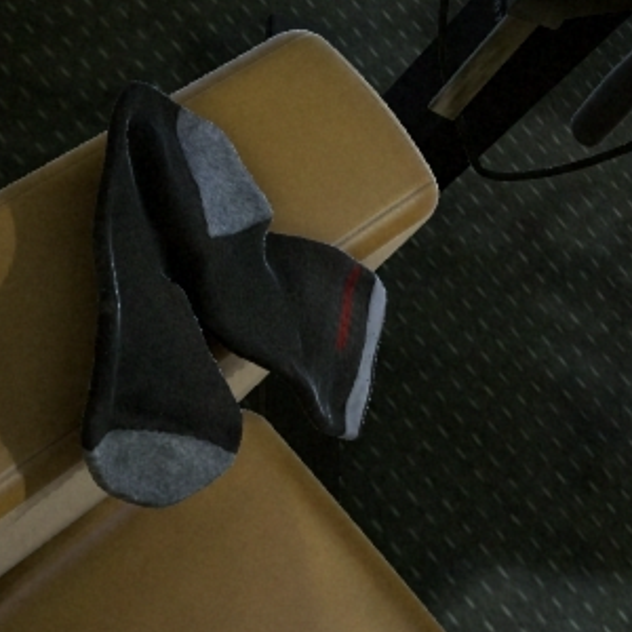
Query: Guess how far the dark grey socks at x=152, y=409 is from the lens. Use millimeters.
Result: 575
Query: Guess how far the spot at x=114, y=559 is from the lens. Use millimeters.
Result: 827
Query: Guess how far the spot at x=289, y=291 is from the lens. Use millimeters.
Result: 645
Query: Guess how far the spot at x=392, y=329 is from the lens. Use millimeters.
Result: 1534
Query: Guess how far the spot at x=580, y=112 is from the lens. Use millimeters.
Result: 931
